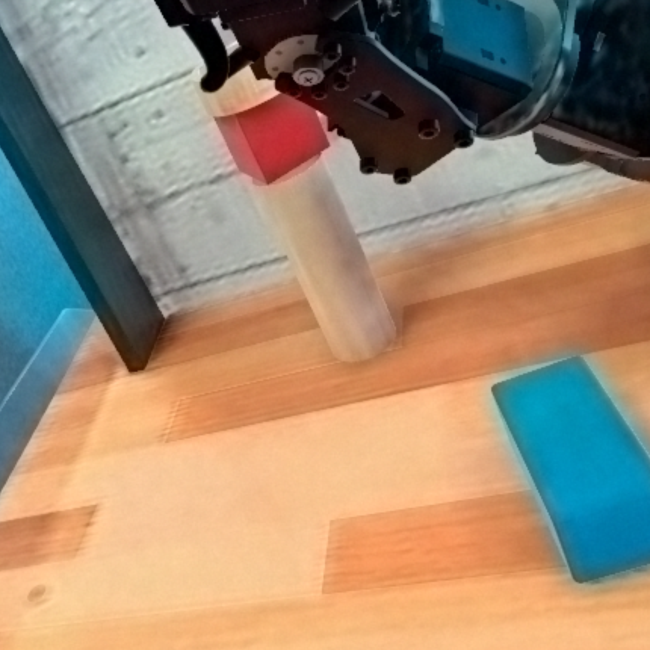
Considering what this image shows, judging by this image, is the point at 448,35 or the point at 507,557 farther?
the point at 507,557

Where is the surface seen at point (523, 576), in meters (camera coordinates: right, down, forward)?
(0.055, 0.071, 0.243)

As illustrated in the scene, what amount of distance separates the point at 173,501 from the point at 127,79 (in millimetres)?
194

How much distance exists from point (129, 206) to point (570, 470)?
26.6 centimetres

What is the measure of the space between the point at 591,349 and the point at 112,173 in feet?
0.777

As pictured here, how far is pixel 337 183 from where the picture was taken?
0.398m

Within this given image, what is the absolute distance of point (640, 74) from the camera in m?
0.236

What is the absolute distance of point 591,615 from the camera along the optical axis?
22.7 cm

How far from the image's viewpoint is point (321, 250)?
1.062 ft

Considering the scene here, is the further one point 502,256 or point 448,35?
point 502,256

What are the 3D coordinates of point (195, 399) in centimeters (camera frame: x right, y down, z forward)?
(-6.1, 3.4, 37.7)

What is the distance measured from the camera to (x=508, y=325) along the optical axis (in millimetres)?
338

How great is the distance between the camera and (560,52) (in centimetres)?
21.5

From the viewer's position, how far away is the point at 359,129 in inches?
8.59

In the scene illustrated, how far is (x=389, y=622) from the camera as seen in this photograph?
0.246 m

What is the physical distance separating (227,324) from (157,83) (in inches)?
4.89
